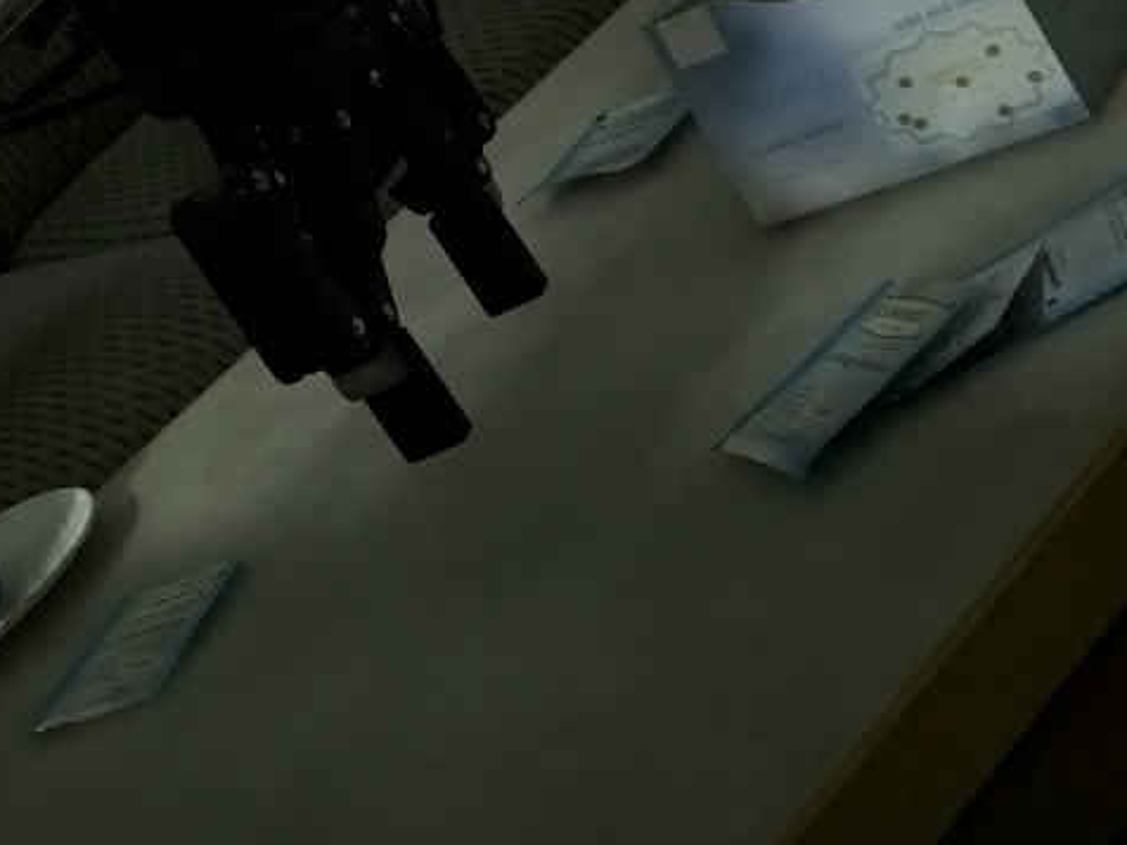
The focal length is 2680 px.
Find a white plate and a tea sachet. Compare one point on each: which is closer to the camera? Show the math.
White plate: at (55, 526), depth ≈ 106.6 cm
Tea sachet: at (784, 424), depth ≈ 75.3 cm
Depths: 75.3 < 106.6
Closer: tea sachet
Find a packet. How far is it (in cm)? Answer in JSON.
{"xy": [136, 675], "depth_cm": 89.6}
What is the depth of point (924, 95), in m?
0.846
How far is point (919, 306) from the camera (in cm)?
75.7
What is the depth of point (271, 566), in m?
0.917
